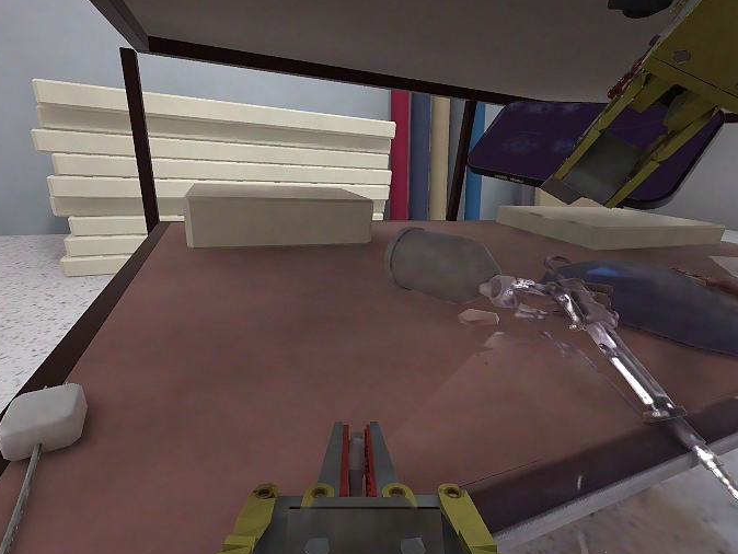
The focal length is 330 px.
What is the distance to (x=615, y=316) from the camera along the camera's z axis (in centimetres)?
35.2

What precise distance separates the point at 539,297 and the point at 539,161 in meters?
0.128

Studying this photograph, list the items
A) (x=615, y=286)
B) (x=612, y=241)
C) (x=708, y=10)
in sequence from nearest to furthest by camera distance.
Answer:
(x=708, y=10), (x=615, y=286), (x=612, y=241)

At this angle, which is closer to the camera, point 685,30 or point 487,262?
point 685,30

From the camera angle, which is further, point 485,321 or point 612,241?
point 612,241

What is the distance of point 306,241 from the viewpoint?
0.710 metres

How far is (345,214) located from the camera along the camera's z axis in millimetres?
723

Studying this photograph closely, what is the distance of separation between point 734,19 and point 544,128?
169mm

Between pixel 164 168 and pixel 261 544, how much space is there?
6.568 ft

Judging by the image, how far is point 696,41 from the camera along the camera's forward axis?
12.0cm

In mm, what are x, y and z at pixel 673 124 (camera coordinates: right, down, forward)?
(131, -66, 151)

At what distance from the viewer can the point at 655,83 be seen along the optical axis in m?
0.141

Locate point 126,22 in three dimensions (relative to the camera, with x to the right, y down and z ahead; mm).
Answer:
(-407, -426, 534)

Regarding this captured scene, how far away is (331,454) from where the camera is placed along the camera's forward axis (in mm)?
149

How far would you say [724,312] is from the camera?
1.752 ft

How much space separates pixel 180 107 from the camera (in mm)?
1612

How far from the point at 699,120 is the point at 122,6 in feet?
2.436
